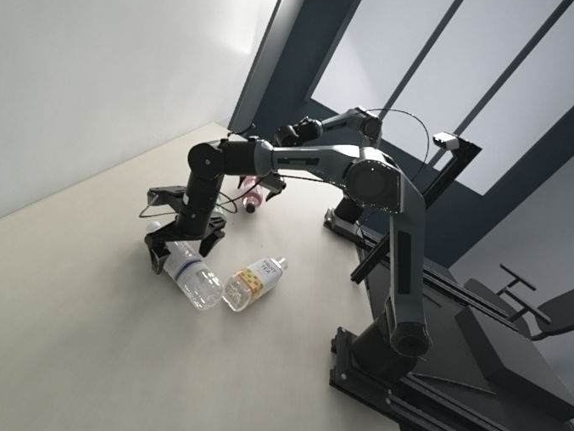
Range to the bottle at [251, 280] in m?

0.537 m

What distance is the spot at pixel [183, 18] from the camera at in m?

0.680 m

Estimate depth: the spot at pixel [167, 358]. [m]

0.410 m

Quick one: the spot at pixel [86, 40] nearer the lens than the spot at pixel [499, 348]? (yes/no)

yes

